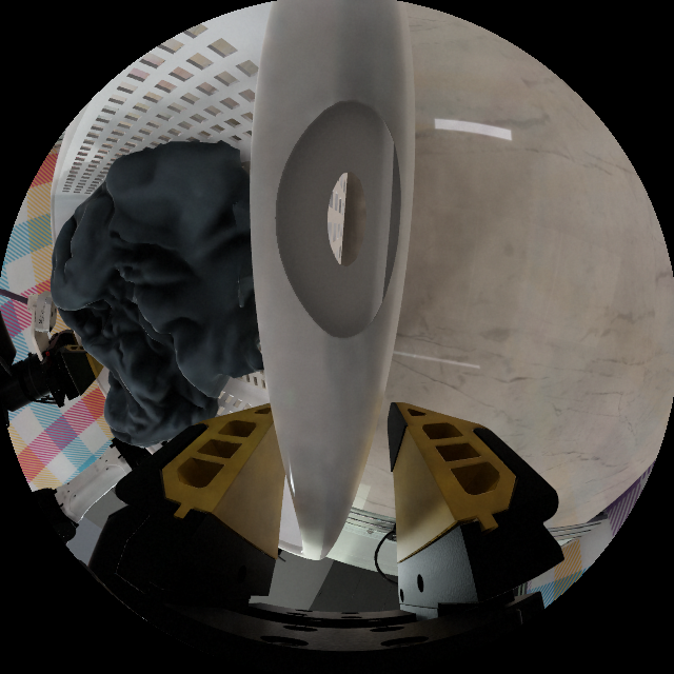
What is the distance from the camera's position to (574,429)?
0.103 m

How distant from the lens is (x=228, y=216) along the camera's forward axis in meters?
0.103

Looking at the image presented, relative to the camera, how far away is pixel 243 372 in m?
0.138

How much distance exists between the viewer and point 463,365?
0.403 feet

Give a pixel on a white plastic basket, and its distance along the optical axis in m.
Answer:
(364, 129), 0.012 m

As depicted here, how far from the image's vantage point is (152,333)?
5.27 inches

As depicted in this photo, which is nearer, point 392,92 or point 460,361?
point 392,92

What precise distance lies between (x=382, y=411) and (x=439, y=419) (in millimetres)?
95

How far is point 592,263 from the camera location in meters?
0.066

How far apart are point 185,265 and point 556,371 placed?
0.237m

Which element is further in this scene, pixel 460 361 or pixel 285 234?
pixel 460 361

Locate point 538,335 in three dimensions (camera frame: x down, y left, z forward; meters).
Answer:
(-0.001, -0.111, 0.097)

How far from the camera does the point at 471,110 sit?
0.061m

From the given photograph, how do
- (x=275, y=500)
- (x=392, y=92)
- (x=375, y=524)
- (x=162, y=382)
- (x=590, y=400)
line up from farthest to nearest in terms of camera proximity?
(x=375, y=524) > (x=162, y=382) > (x=590, y=400) > (x=275, y=500) > (x=392, y=92)

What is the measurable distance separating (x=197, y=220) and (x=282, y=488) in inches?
5.25

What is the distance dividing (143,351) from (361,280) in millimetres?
204

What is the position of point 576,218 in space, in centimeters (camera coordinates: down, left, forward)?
(-5.9, -11.9, 6.2)

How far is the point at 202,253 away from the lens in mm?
110
